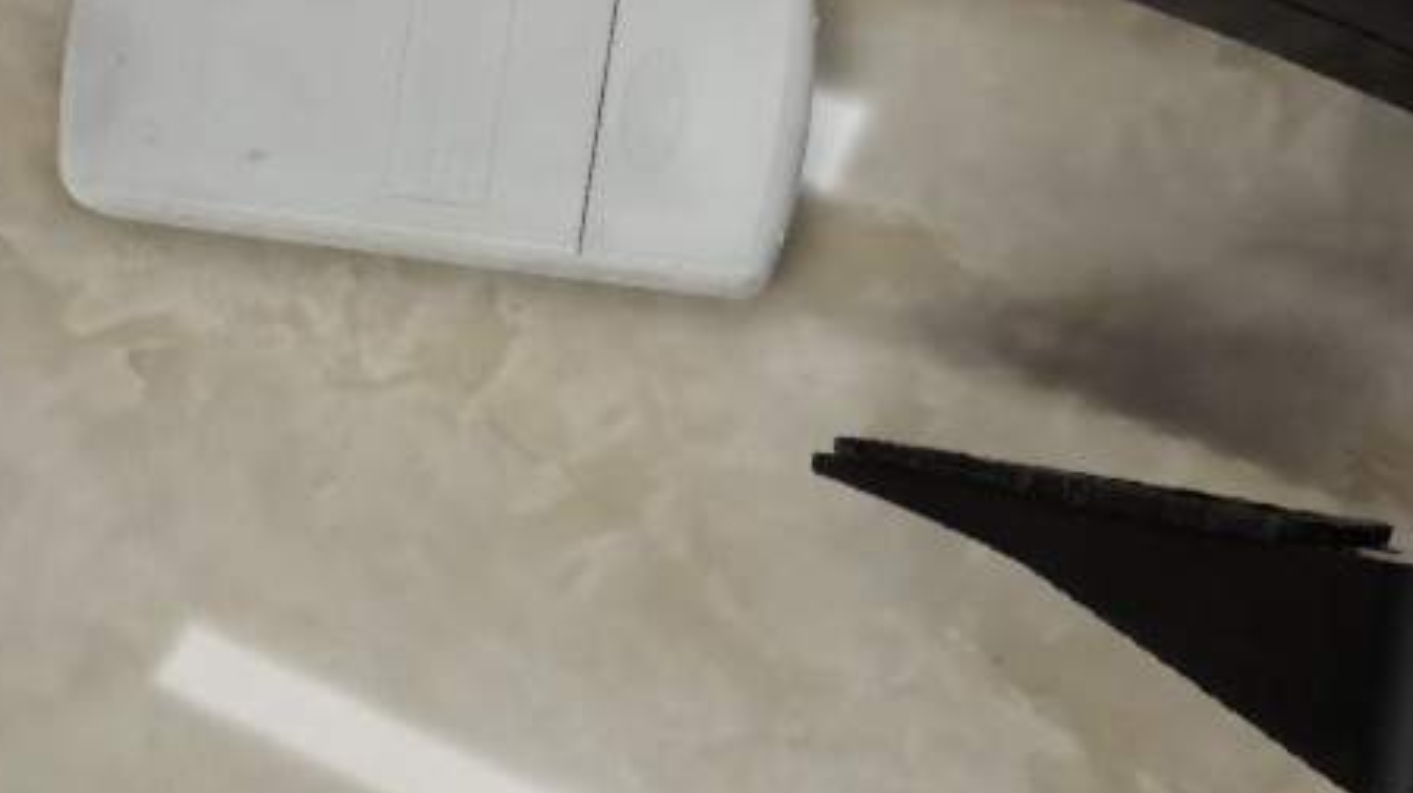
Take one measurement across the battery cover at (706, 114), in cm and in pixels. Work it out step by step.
Actual size ≈ 3.3 cm
Endpoints: (604, 100), (808, 129)
Size in pixels = sqrt((808 - 604)^2 + (129 - 100)^2) = 206 px
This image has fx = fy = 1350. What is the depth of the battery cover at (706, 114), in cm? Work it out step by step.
Depth = focal length * actual size / size in pixels = 1350 * 3.3 / 206 = 21.6 cm
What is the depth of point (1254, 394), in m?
0.216
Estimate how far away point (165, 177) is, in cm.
23.6
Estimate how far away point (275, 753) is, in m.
0.253
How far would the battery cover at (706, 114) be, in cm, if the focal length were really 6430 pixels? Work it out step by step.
Depth = focal length * actual size / size in pixels = 6430 * 3.3 / 206 = 103.0 cm
